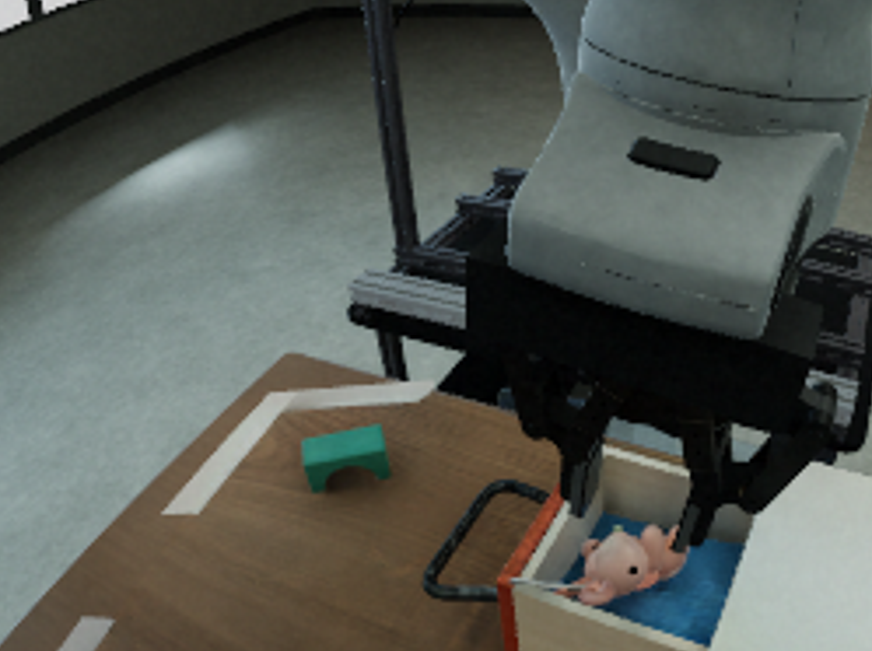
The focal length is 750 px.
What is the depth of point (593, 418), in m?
0.293
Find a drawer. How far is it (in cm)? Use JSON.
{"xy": [548, 642], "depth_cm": 37.6}
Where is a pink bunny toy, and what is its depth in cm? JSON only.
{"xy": [600, 582], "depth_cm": 36.7}
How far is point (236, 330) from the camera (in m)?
1.899
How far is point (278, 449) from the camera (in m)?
0.563
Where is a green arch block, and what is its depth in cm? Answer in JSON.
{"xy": [376, 460], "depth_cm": 52.1}
